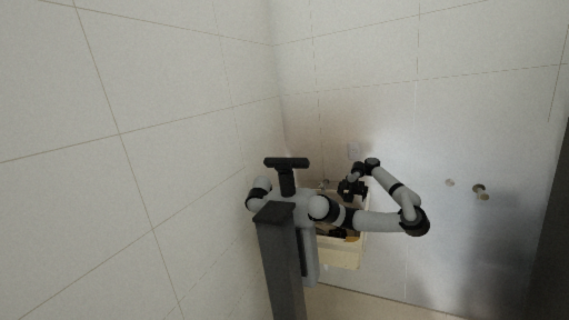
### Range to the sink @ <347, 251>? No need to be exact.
1.1 meters

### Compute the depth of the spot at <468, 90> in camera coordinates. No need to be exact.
1.2 meters

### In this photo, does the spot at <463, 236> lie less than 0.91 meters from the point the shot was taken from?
No

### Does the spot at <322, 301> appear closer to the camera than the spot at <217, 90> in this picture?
No

